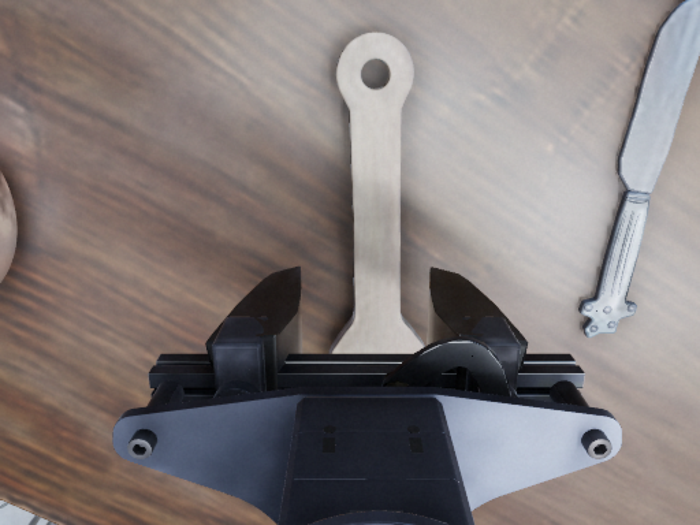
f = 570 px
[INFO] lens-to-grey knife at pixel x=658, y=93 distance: 18.8 centimeters
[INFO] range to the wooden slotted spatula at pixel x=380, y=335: 21.4 centimeters
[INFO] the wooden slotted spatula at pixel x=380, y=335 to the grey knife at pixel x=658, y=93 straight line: 12.6 centimeters
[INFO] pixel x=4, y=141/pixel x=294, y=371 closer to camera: pixel x=294, y=371
